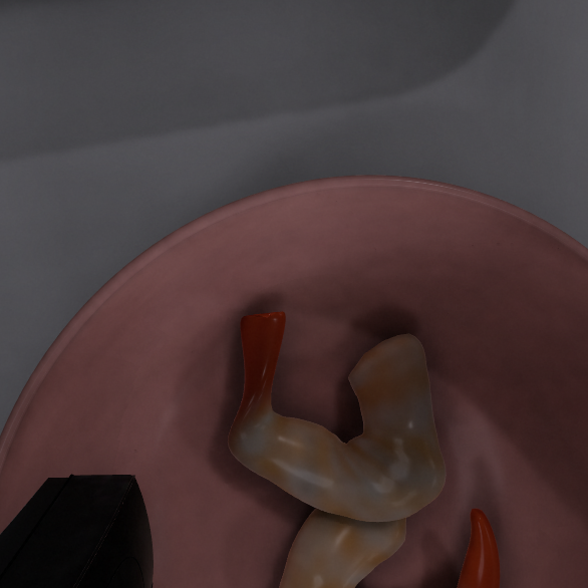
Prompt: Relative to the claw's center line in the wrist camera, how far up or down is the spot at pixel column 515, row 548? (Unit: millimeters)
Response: 49 millimetres down

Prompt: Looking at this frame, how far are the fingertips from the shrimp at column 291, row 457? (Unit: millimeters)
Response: roughly 55 millimetres

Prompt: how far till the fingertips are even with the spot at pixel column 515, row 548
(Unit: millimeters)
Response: roughly 55 millimetres

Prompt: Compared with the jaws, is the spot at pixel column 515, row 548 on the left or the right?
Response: right

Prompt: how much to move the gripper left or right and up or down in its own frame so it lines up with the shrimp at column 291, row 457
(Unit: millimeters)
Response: 16 millimetres left, 21 millimetres down

